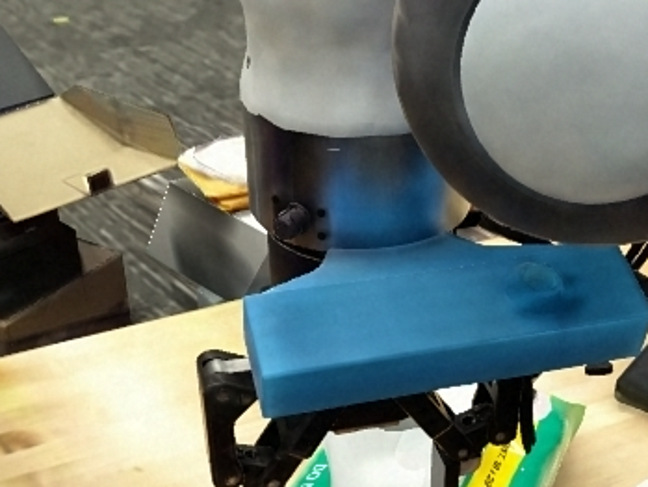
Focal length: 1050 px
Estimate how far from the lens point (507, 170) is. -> 10.1 in
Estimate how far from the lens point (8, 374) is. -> 32.8 in
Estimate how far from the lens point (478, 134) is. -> 10.0 in
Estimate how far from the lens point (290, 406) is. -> 13.3 in
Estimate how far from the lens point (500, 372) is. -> 13.9 in
